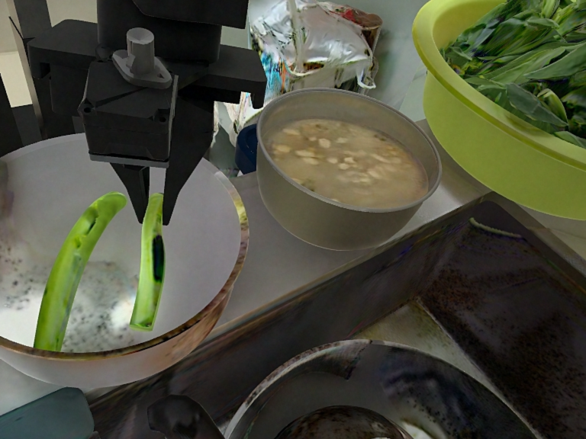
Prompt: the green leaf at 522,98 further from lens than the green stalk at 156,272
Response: Yes.

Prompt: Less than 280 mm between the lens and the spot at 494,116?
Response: No.

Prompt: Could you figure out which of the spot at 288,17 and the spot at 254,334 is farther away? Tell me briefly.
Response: The spot at 288,17, it's more distant.

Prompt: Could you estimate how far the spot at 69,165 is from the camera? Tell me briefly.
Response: Roughly 291 mm from the viewpoint.

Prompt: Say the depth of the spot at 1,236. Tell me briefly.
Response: About 273 mm from the camera.

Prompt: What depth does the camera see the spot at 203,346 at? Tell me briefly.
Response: Close to 312 mm.

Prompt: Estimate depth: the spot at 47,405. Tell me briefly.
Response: Depth: 236 mm.

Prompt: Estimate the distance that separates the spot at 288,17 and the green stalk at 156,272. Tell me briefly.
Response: About 677 mm, straight-line.

